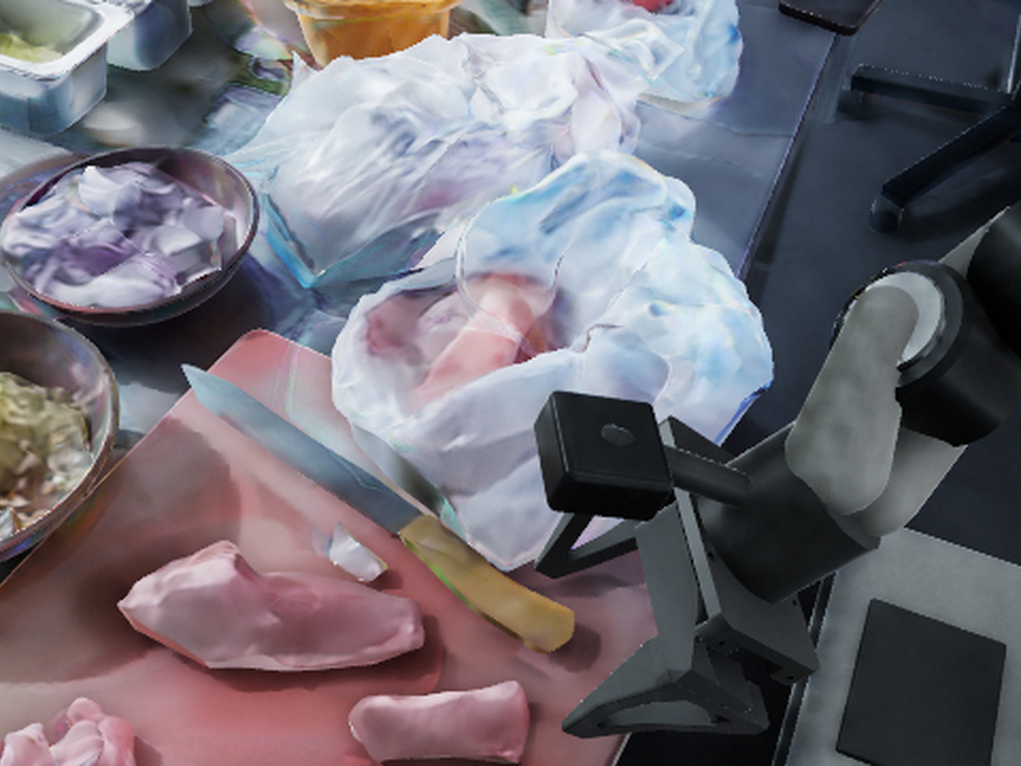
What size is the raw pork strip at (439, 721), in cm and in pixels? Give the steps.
Physical size ≈ 8.7 cm
Edges: (348, 721), (529, 721)
Size in the image = 529 − 348 = 181 px
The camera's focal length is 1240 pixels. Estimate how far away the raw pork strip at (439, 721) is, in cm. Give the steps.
Distance = focal length × physical size ÷ size in the image = 1240 × 8.7 ÷ 181 = 59.6 cm
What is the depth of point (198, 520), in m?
0.676
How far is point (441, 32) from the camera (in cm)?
99.4
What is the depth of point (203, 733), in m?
0.593
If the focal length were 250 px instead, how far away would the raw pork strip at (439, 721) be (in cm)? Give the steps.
Distance = focal length × physical size ÷ size in the image = 250 × 8.7 ÷ 181 = 12.0 cm
